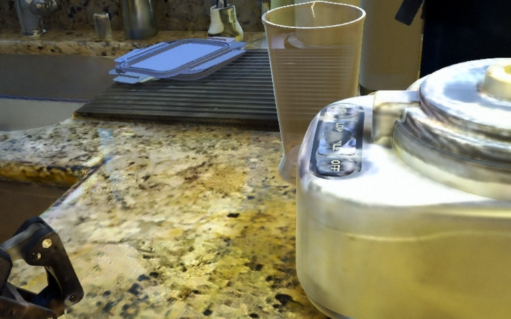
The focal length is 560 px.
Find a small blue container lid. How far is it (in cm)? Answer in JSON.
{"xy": [166, 57], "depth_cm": 97.0}
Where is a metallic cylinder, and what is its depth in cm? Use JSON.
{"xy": [135, 14], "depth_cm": 118.8}
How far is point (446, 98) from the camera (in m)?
0.394
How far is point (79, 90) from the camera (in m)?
1.272
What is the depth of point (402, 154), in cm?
39.6
